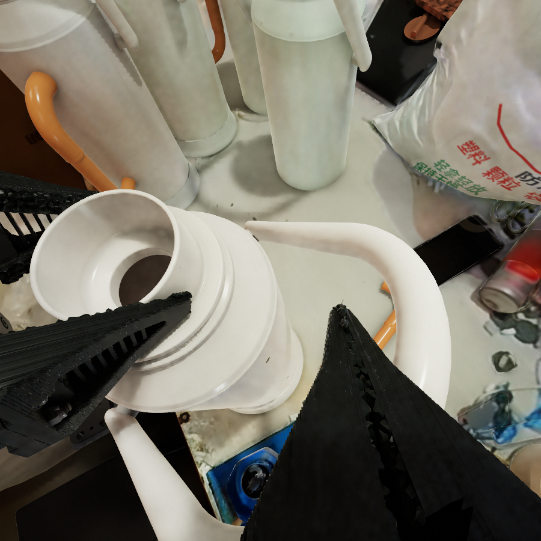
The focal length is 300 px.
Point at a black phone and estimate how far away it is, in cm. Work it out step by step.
Location: (463, 241)
Edge pixels: (446, 229), (470, 266)
Size in pixels = √((470 - 446)² + (266 - 229)²) = 44 px
Real size ≈ 8.0 cm
Depth = focal length × real size / size in pixels = 300 × 8.0 / 44 = 54.5 cm
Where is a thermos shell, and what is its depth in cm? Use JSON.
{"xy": [287, 17], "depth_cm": 35.6}
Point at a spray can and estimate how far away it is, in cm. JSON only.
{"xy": [539, 247], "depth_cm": 48.4}
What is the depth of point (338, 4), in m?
0.304
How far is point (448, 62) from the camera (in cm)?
47.0
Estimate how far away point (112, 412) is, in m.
0.220
